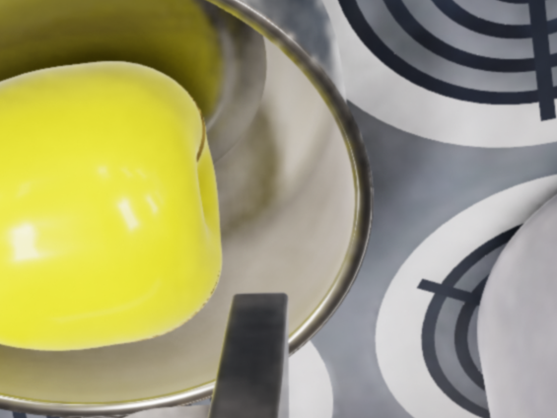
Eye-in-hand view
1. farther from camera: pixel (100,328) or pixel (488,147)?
pixel (488,147)
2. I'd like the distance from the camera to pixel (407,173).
Roughly 30.9 cm from the viewpoint.
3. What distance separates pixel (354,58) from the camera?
Roughly 28.7 cm.
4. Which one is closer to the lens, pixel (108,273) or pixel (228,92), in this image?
Pixel (108,273) is closer.
